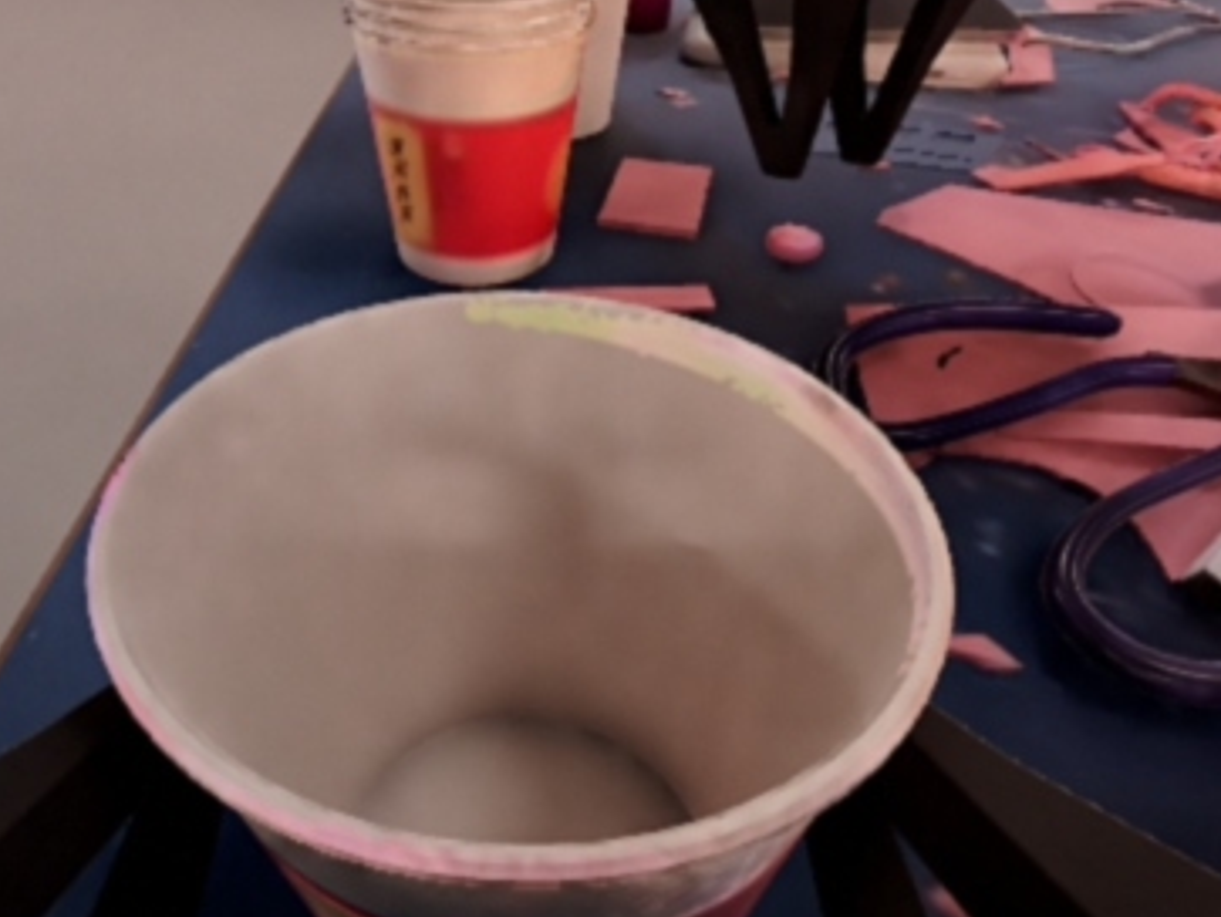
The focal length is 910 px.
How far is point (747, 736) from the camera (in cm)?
12.1
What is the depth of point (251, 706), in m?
0.109
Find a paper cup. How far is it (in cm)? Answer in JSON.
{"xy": [426, 514], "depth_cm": 12.9}
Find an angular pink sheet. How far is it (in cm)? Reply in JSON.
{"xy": [1043, 227], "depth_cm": 32.6}
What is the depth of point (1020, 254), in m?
0.311
